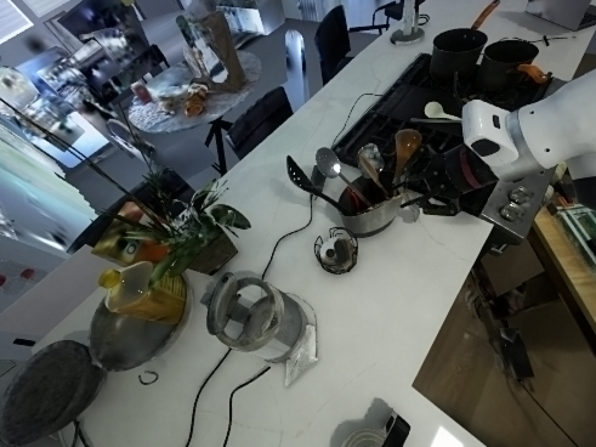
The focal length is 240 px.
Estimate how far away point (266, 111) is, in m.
1.271
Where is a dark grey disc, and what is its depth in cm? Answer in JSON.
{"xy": [67, 394], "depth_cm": 61.8}
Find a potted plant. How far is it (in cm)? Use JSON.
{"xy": [191, 250], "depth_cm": 65.3}
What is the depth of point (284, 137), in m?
1.078
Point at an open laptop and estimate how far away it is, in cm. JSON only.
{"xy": [572, 6], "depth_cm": 107.2}
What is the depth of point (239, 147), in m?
1.202
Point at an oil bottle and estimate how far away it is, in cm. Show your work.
Position in the image: (165, 300)
Endpoints: (135, 316), (147, 261)
Size in pixels = sqrt((147 - 135)^2 + (316 - 261)^2) = 56 px
True size: about 14.1 cm
Depth = focal length * true size / size in pixels = 240 * 14.1 / 56 = 60.4 cm
